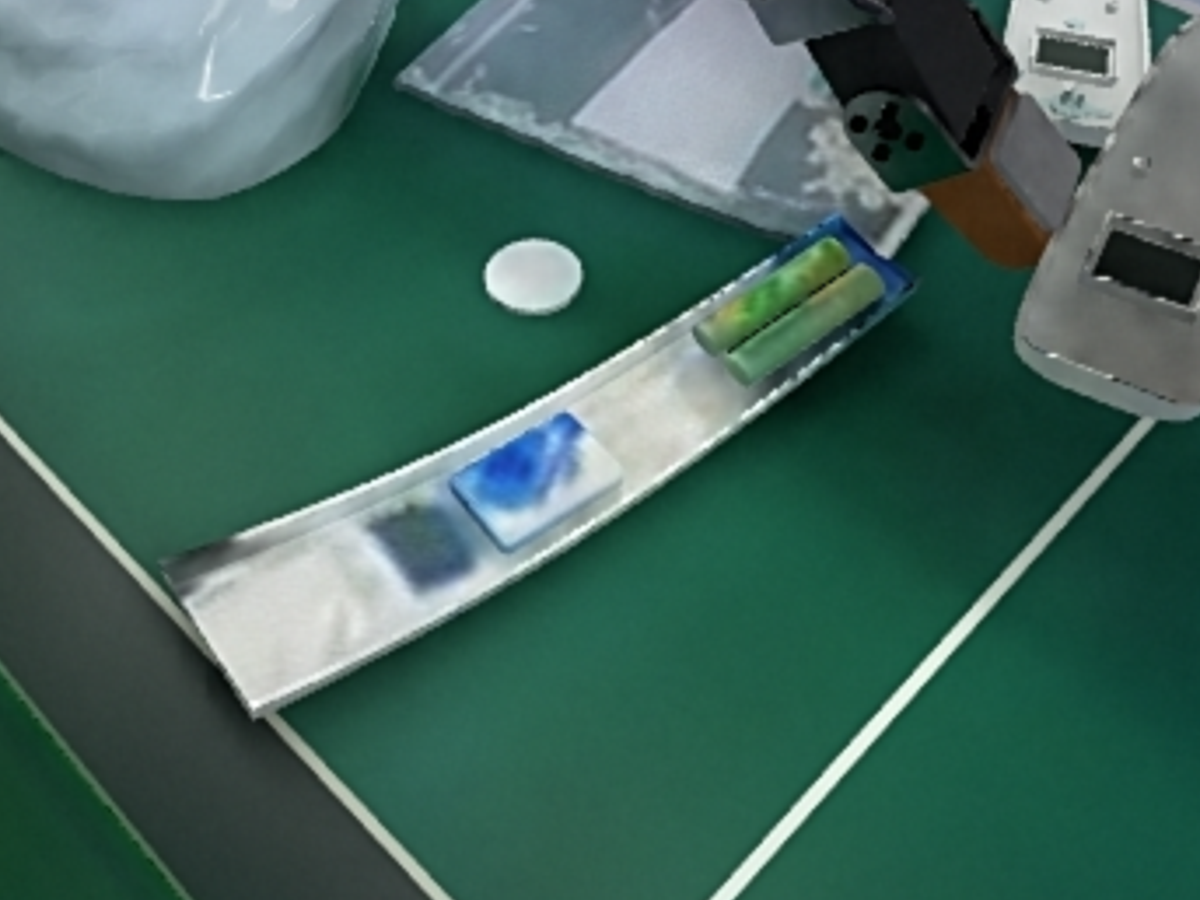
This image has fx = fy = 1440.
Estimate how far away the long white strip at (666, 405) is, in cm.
34.8
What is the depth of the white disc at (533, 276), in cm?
39.1
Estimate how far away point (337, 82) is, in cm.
41.8
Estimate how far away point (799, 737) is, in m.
0.293
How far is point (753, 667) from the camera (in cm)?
30.4
